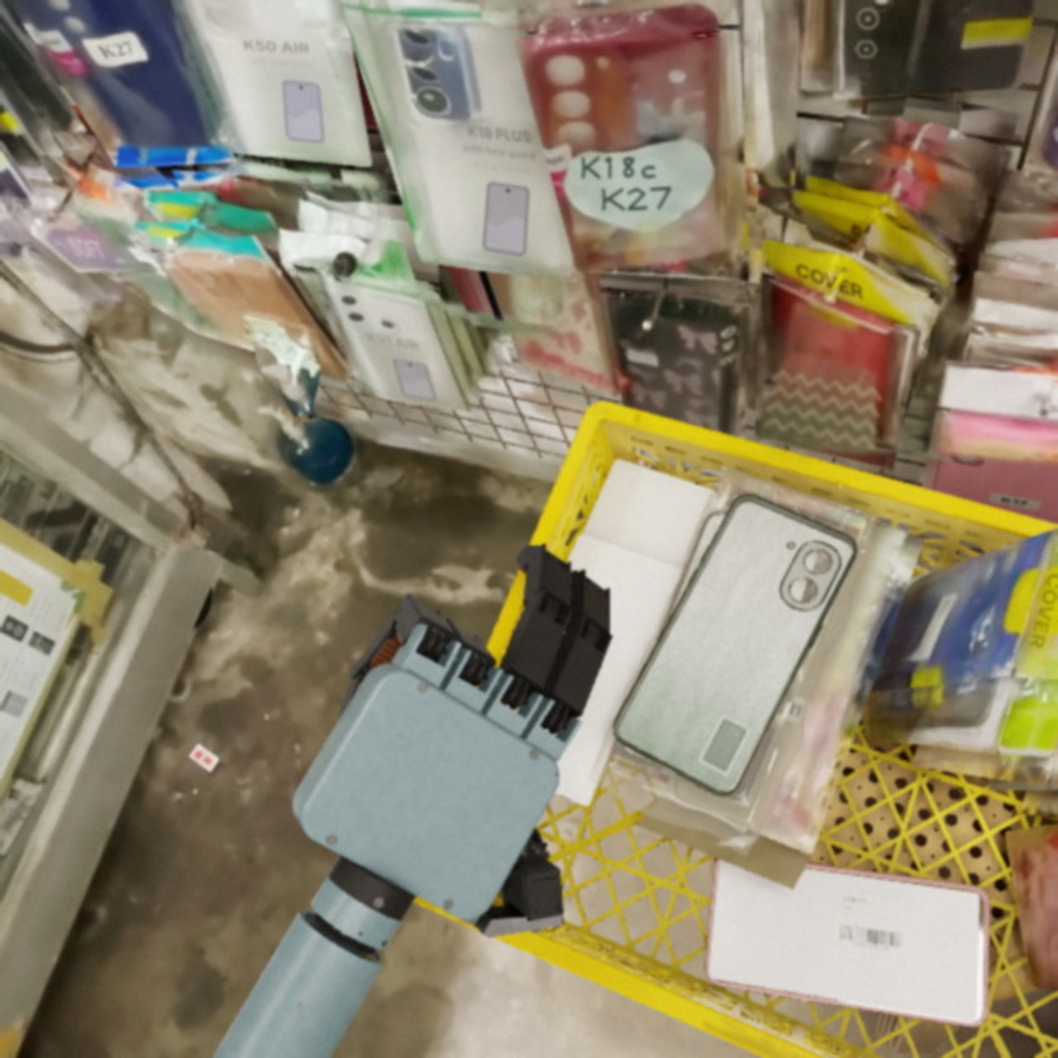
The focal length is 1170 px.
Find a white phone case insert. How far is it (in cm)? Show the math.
Location: (873, 943)
Endpoints: (714, 920), (978, 958)
Apparent size = sqrt((978 - 714)^2 + (958 - 920)^2) = 267 px
Real size ≈ 15.8 cm
Depth = focal length * real size / apparent size = 1170 * 15.8 / 267 = 69.2 cm
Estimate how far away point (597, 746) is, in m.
0.727
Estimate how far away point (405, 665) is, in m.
0.561
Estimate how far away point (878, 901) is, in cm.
72.7
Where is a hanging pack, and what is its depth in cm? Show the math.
Location: (838, 367)
Endpoints: (757, 339), (913, 371)
Apparent size = sqrt((913 - 757)^2 + (371 - 339)^2) = 159 px
Real size ≈ 10.9 cm
Depth = focal length * real size / apparent size = 1170 * 10.9 / 159 = 80.2 cm
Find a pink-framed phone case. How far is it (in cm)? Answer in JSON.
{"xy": [865, 873], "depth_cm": 73.3}
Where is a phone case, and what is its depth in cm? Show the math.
Location: (724, 667)
Endpoints: (668, 770), (801, 515)
Apparent size = sqrt((801 - 668)^2 + (770 - 515)^2) = 288 px
Real size ≈ 17.4 cm
Depth = focal length * real size / apparent size = 1170 * 17.4 / 288 = 70.7 cm
